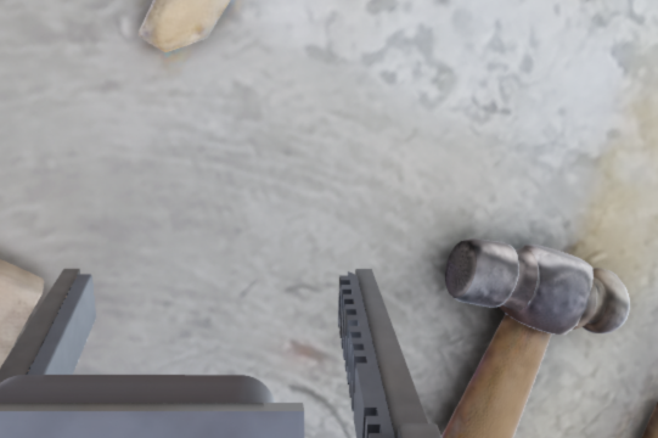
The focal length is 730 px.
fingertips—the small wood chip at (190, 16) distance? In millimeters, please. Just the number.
118

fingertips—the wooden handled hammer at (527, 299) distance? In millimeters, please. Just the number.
170

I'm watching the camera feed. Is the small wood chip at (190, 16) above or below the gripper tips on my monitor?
above

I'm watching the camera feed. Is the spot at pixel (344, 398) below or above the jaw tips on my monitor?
below

